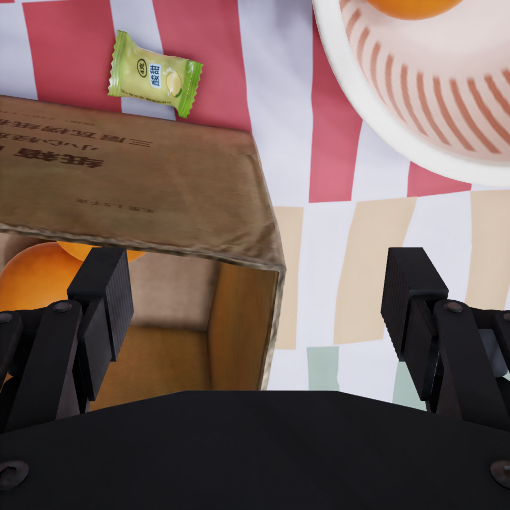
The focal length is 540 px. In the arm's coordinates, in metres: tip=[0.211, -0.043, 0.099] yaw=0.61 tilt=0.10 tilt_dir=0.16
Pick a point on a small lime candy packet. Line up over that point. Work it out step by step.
Small lime candy packet: at (155, 82)
Going straight down, the gripper lands at: (225, 96)
Error right in the image ~ -0.035 m
Error up in the image ~ 0.011 m
Image right, in the arm's axes = (cos(yaw), sin(yaw)) = (cos(0.61), sin(0.61)) = (0.820, 0.573)
Image up, in the arm's axes = (-sin(yaw), cos(yaw)) = (-0.573, 0.820)
Move = error right * image right + error up * image up = -0.035 * (0.820, 0.573) + 0.011 * (-0.573, 0.820) = (-0.035, -0.011) m
Target = tip + move = (0.211, -0.043) + (-0.035, -0.011) = (0.176, -0.054) m
Length of the move = sqrt((-0.035)**2 + (-0.011)**2) = 0.037 m
Lined up to begin with (within 0.02 m)? 0.037 >= 0.02, so no
